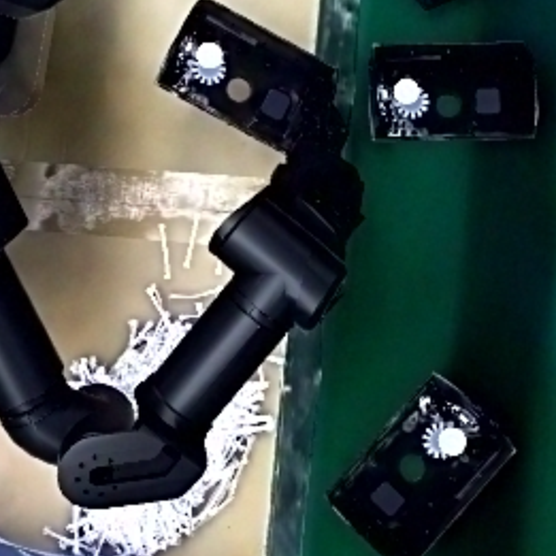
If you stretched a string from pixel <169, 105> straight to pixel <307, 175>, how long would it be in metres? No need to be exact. approximately 0.3 meters
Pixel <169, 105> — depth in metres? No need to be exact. approximately 1.6 meters
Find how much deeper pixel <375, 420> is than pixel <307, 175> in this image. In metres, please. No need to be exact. approximately 0.2 meters
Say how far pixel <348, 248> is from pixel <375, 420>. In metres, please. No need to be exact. approximately 0.2 meters
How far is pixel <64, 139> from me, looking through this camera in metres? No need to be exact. approximately 1.6 meters
